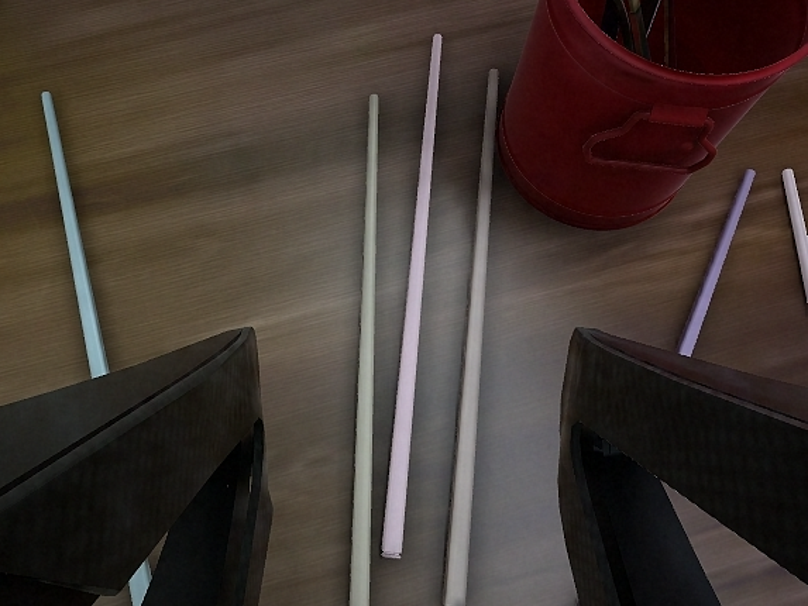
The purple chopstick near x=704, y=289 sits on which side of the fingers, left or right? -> right
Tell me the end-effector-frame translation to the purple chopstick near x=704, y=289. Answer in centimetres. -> 14.1 right; 8.0 down; 19.4 forward
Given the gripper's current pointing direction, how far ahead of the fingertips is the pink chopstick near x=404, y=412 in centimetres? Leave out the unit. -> 15.5
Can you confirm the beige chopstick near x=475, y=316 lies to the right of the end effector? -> Yes.
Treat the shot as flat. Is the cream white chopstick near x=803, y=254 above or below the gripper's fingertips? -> Above.
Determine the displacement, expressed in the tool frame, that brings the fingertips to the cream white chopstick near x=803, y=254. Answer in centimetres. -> 18.8 right; 6.9 down; 20.6 forward
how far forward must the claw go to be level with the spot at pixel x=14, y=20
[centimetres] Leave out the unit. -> 28.7
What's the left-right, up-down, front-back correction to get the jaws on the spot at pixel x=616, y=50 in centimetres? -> 7.1 right; 2.2 up; 14.3 forward
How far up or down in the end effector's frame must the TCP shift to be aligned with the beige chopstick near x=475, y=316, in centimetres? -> 8.7 down
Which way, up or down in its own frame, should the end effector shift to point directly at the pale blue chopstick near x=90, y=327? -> down
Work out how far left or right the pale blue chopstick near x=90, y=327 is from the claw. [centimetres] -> 11.5 left
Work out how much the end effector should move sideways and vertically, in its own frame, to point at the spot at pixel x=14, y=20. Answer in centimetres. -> 17.2 left; 2.0 up
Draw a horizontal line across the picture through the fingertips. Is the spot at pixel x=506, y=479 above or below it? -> Below.
